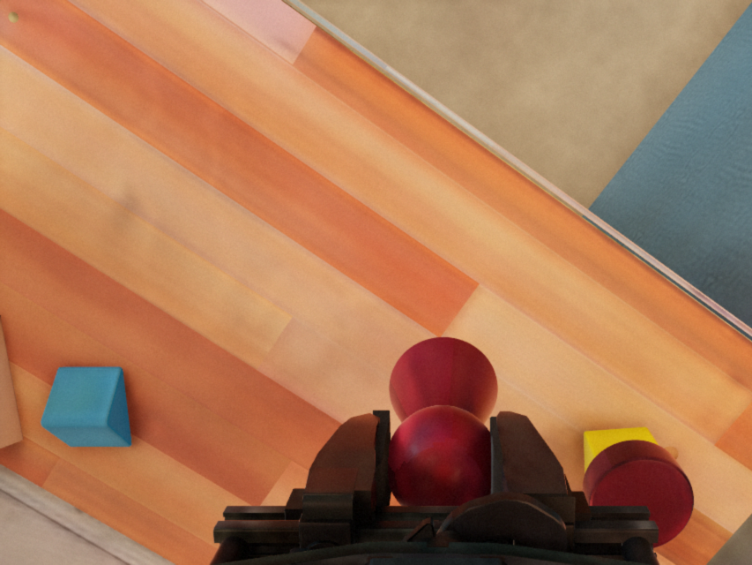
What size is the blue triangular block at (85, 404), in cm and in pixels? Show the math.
Physical size ≈ 3.8 cm
Endpoints: (85, 367), (85, 446)
Apparent size = 446 − 367 = 79 px
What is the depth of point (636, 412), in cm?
30.8
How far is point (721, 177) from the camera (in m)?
0.627
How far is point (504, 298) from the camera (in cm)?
29.5
